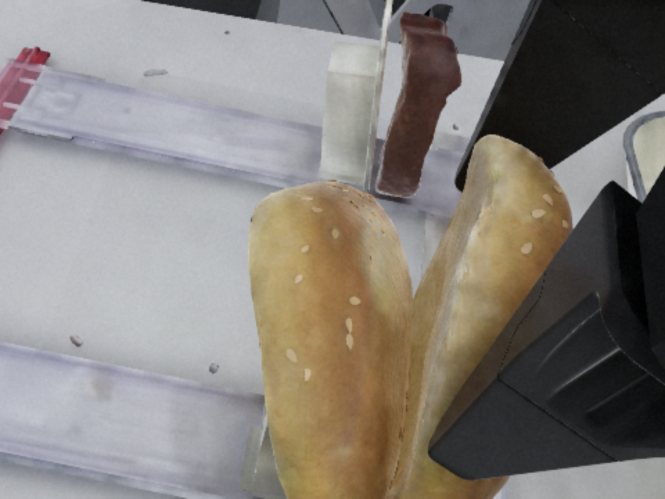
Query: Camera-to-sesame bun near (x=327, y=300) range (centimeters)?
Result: 22.2 cm
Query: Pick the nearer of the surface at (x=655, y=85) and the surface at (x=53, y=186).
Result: The surface at (x=655, y=85)
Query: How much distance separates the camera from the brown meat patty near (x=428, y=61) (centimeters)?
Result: 33.2 cm
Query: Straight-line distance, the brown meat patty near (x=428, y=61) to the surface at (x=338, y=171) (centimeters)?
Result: 6.0 cm
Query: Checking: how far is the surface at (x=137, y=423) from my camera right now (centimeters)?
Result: 28.4 cm
